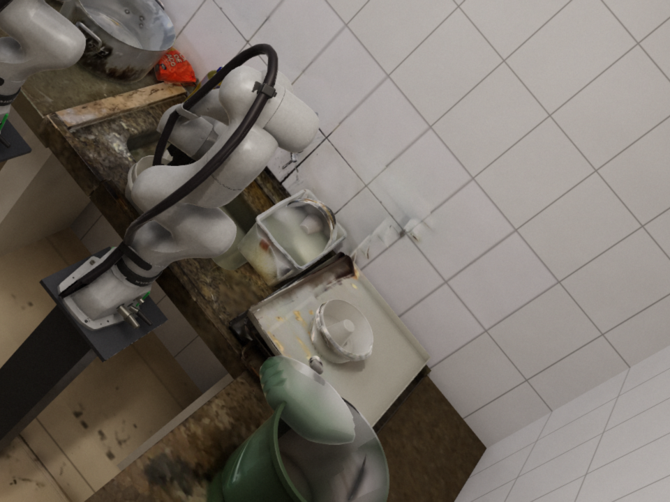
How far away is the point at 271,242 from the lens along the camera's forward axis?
8.138 feet

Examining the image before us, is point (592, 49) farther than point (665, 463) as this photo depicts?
Yes

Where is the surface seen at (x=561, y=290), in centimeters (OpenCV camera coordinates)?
(64.1, 11.2, 247.8)

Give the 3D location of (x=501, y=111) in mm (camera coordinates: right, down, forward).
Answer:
(454, -380, 2384)

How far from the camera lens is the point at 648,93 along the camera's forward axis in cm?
219.4

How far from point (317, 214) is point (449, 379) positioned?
668 millimetres

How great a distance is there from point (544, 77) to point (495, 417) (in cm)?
106.4

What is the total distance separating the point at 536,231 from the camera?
245.3 centimetres

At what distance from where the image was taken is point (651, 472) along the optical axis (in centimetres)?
177.0

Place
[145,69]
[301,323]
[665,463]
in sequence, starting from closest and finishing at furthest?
1. [665,463]
2. [301,323]
3. [145,69]

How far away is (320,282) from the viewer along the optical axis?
257.2 centimetres

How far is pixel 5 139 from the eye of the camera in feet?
7.197

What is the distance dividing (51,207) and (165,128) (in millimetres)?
1084

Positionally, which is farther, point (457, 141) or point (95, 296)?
point (457, 141)

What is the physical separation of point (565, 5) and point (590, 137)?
1.124 feet

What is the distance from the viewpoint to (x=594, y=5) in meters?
2.182

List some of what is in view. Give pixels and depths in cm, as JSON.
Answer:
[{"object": "ring mould", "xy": [347, 331], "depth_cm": 238.7}, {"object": "translucent plastic tub", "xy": [284, 240], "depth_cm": 255.4}]

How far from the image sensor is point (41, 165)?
101.13 inches
